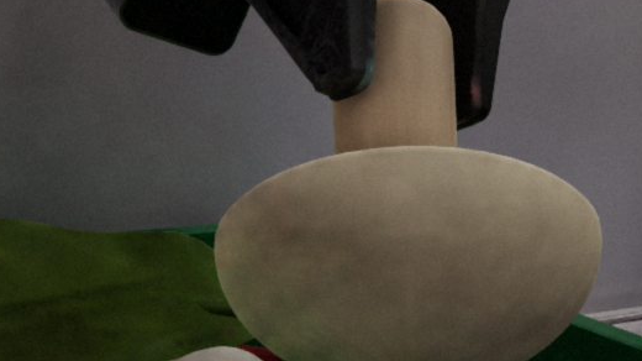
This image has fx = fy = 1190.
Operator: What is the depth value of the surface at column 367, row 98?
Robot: Around 243 mm.
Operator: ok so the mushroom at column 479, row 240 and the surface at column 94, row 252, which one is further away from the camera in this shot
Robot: Looks like the surface at column 94, row 252.
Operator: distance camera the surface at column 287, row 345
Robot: Roughly 231 mm.
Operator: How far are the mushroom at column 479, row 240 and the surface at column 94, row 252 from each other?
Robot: Around 206 mm, point to point.
